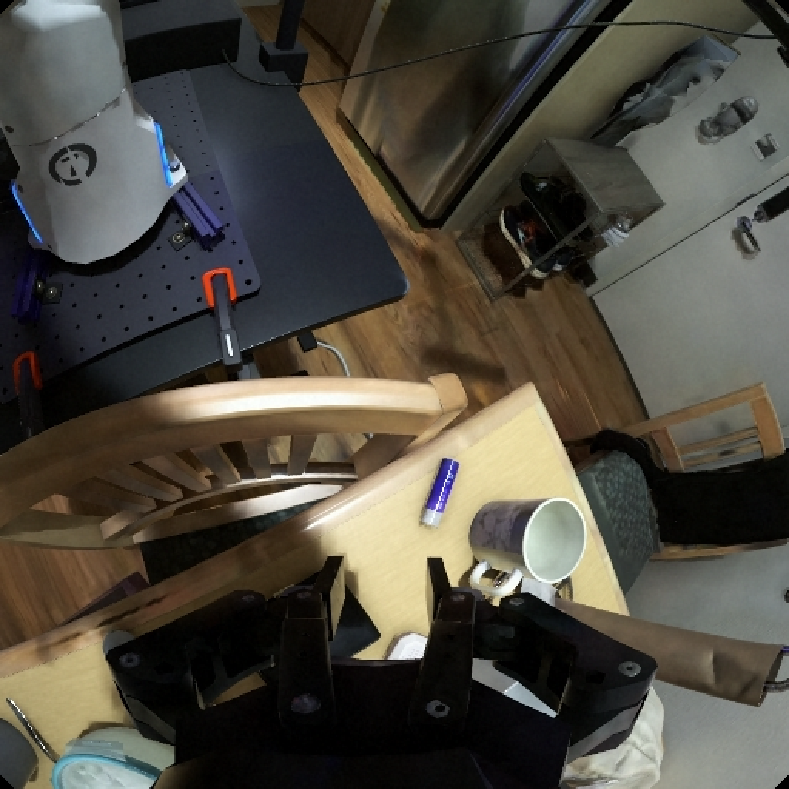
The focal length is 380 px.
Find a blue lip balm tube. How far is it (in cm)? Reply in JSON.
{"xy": [446, 470], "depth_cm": 35.5}
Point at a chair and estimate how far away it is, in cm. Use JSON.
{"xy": [364, 401], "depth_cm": 25.6}
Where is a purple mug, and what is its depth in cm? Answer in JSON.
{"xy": [558, 533], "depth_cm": 33.3}
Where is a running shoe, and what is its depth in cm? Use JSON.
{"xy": [515, 222], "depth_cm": 121.8}
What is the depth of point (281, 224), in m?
0.373
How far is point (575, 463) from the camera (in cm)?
141.5
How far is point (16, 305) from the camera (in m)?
0.222
